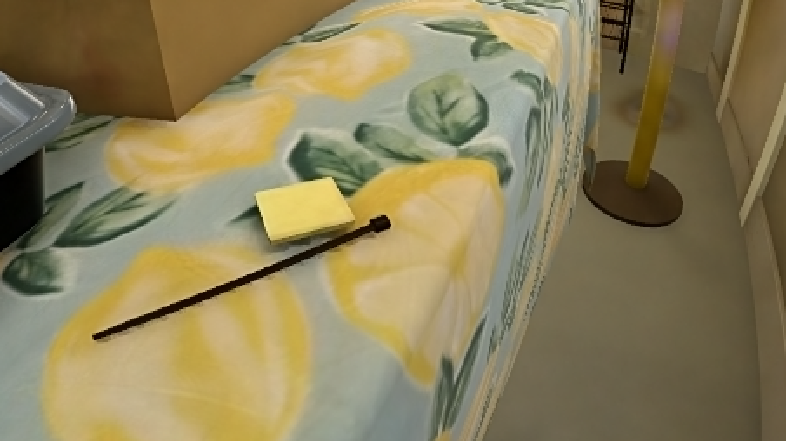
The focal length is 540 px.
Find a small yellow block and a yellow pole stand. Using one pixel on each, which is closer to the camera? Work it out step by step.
Small yellow block: pixel (293, 207), depth: about 16.0 cm
Yellow pole stand: pixel (625, 181), depth: about 137.2 cm
Depths: 16.0 < 137.2
Closer to the camera: small yellow block
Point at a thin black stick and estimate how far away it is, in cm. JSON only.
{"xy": [383, 224], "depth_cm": 15.2}
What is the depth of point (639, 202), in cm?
131.2
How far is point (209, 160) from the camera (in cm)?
19.5
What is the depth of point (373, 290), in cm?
13.7
